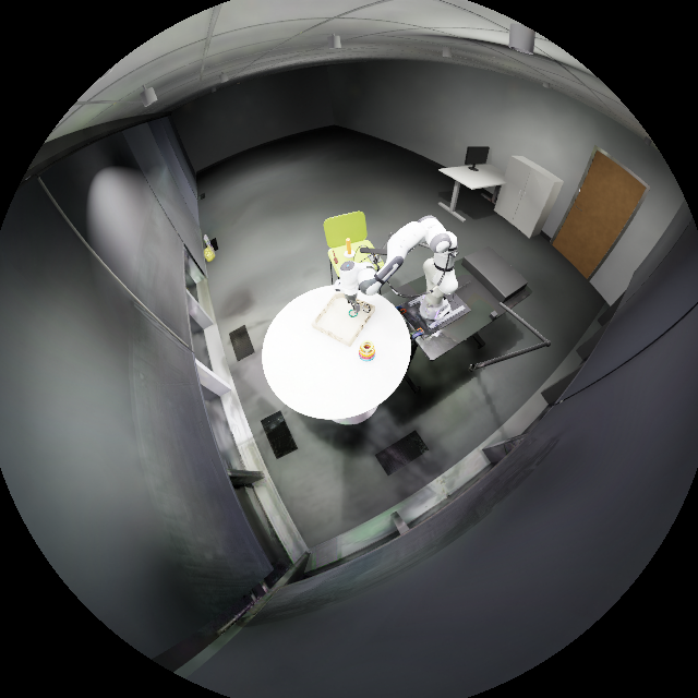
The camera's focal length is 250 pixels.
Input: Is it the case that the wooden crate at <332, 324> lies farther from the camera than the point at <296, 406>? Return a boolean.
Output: true
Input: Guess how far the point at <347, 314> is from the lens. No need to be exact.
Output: I'd estimate 159 centimetres.
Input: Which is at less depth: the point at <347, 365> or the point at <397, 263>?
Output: Pretty sure it's the point at <397, 263>.
